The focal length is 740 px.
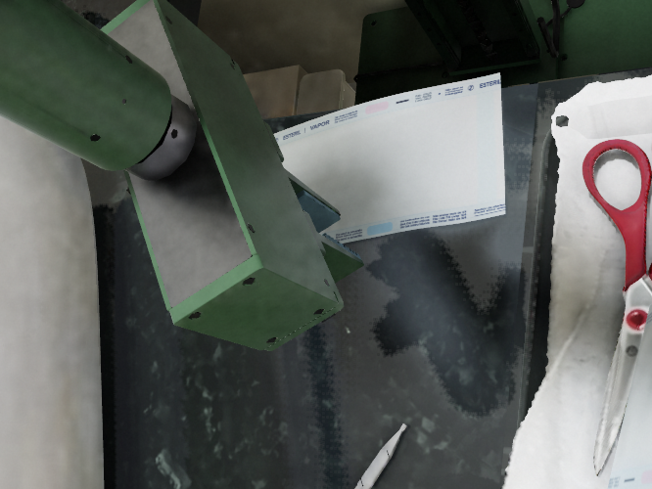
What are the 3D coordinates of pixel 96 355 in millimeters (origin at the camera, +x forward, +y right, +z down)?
(496, -154, 74)

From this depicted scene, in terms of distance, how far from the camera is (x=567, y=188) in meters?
0.443

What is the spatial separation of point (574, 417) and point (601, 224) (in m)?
0.114

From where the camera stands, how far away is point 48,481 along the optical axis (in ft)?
1.367

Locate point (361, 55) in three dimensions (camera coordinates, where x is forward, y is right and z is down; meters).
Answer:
(1.298, 0.063, -0.332)

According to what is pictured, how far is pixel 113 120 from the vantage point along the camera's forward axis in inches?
10.16

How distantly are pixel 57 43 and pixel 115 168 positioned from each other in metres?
0.061

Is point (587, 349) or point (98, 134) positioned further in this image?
point (587, 349)

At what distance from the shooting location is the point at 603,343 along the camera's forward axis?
16.42 inches

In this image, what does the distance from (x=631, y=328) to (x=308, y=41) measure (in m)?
1.154

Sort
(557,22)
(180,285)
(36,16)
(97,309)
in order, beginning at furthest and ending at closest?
1. (557,22)
2. (97,309)
3. (180,285)
4. (36,16)

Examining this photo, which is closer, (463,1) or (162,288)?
(162,288)

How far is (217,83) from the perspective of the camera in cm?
34.3

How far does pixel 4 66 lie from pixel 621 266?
34.2 centimetres

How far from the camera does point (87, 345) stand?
0.487 meters

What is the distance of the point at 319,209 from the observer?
42.8 centimetres

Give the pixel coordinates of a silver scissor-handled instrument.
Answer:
(376, 465)

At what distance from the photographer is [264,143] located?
35.6 cm
